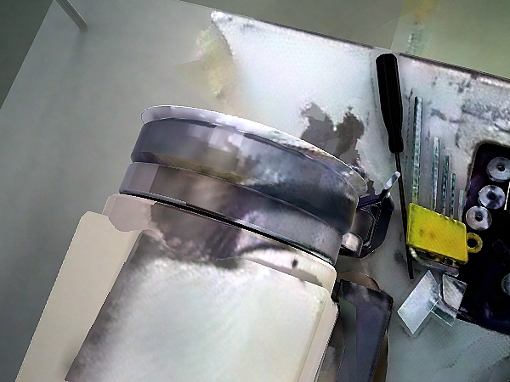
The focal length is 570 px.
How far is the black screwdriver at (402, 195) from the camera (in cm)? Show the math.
Physical size ≈ 20.6 cm
Edges: (385, 53), (413, 279)
Size in the image = √((413 − 385)² + (279 − 53)²) = 228 px
Distance = focal length × physical size ÷ size in the image = 570 × 20.6 ÷ 228 = 51.5 cm
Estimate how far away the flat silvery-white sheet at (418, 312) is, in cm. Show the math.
Physical size ≈ 3.7 cm
Edges: (404, 322), (440, 298)
Size in the image = √((440 − 404)² + (322 − 298)²) = 43 px
Distance = focal length × physical size ÷ size in the image = 570 × 3.7 ÷ 43 = 49.0 cm
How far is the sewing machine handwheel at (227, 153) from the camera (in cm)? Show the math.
Physical size ≈ 11.6 cm
Edges: (144, 124), (358, 199)
Size in the image = √((358 − 144)² + (199 − 124)²) = 227 px
Distance = focal length × physical size ÷ size in the image = 570 × 11.6 ÷ 227 = 29.1 cm
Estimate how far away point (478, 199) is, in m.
0.510
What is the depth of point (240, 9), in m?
1.512
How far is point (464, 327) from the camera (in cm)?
46.6
